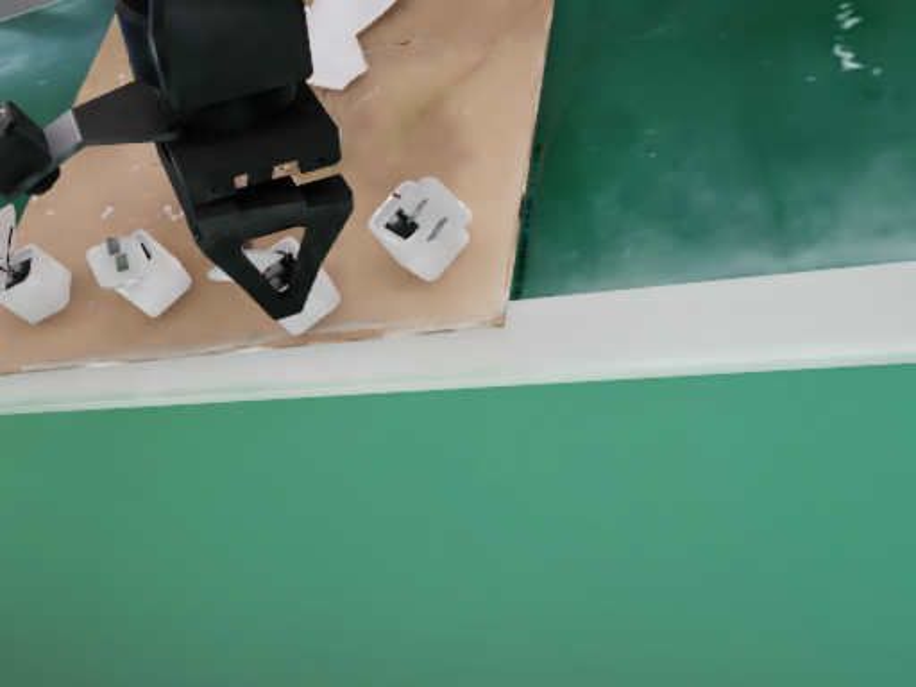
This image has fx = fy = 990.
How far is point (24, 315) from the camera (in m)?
0.602
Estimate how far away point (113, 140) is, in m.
0.392
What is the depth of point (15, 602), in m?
0.518
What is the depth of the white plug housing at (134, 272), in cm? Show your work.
Physical size ≈ 3.3 cm
Edge pixels: (118, 289), (160, 247)
Apparent size = √((160 − 118)² + (289 − 247)²) = 59 px
Distance = focal length × physical size ÷ apparent size = 990 × 3.3 ÷ 59 = 55.4 cm
